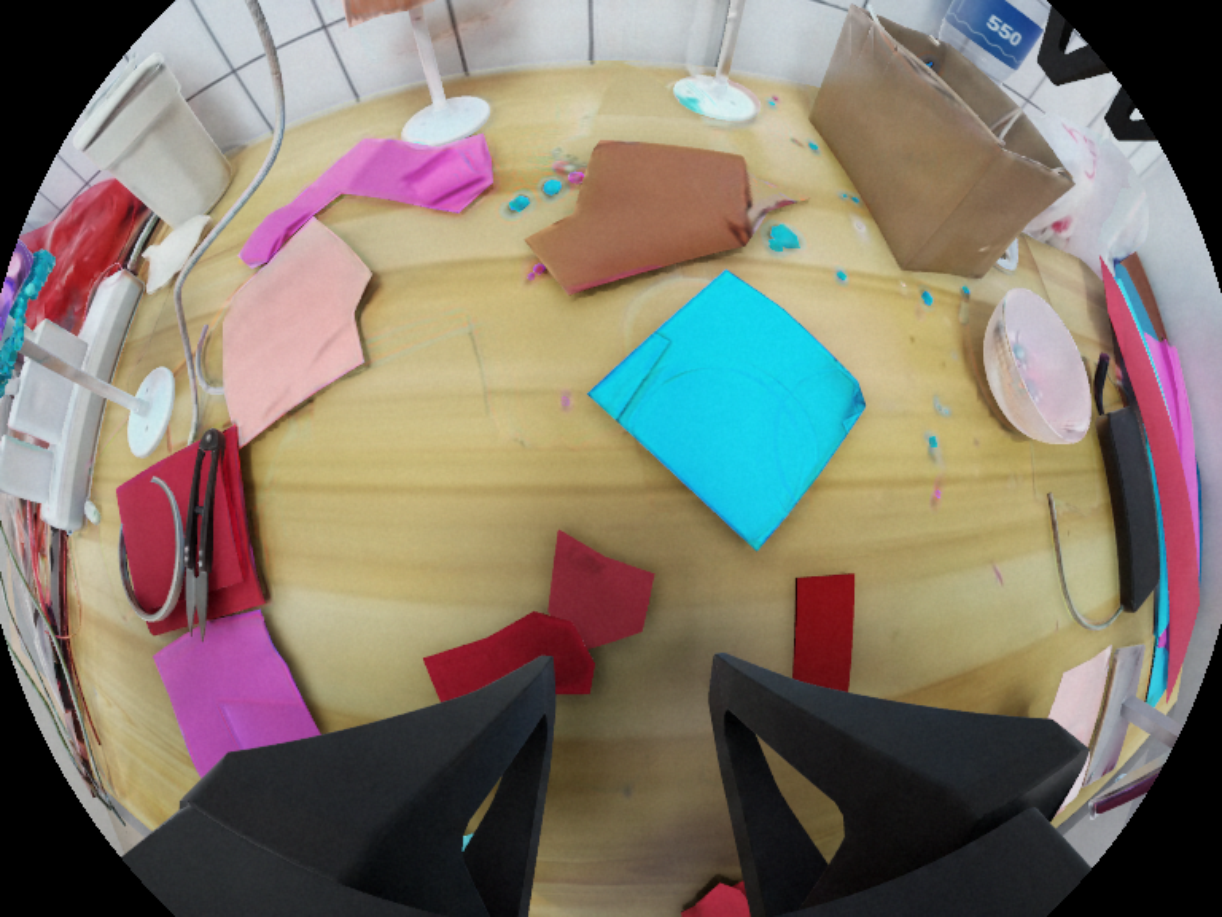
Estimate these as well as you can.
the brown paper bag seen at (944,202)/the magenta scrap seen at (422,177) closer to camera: the brown paper bag
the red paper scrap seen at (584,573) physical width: 38 millimeters
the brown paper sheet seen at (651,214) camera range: 192 millimeters
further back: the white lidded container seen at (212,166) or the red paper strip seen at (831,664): the white lidded container
